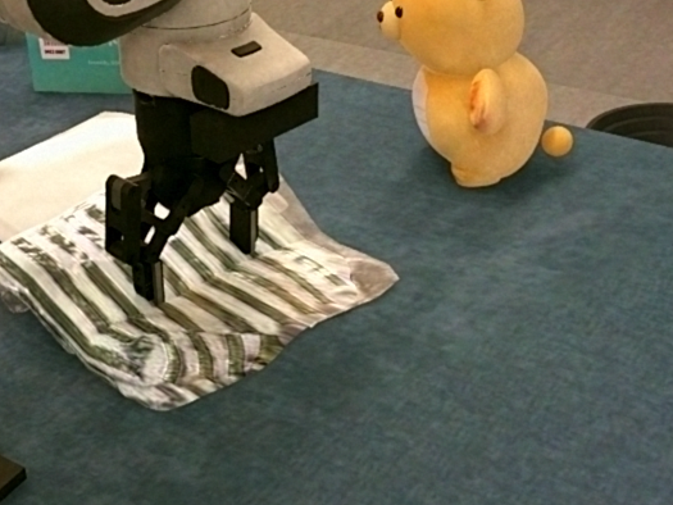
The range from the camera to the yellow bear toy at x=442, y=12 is 91.2 cm.
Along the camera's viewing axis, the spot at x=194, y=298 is 78.8 cm out.
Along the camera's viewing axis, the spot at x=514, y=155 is 96.3 cm out.
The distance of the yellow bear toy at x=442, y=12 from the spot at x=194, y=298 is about 32.3 cm.
